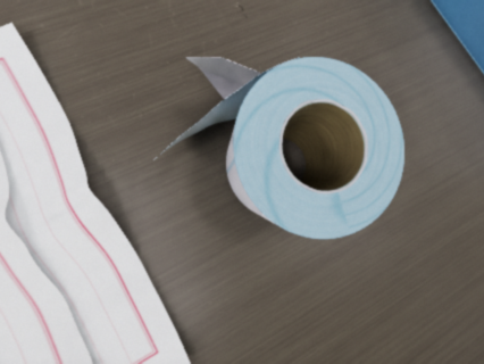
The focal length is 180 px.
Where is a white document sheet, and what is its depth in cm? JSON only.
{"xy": [48, 214], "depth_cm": 11.5}
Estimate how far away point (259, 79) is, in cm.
8.4
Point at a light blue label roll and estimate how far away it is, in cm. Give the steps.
Pixel: (333, 91)
Edges: (231, 94), (394, 195)
Span in pixels = sqrt((394 - 231)**2 + (195 - 94)**2) = 192 px
Actual span ~ 9.5 cm
Depth = focal length * actual span / span in pixels = 180 * 9.5 / 192 = 8.9 cm
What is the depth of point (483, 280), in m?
0.17
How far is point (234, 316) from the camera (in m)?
0.14
